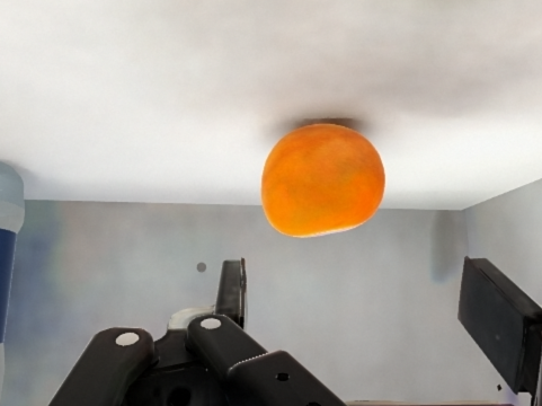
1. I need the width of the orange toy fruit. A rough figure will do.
5 cm or so.
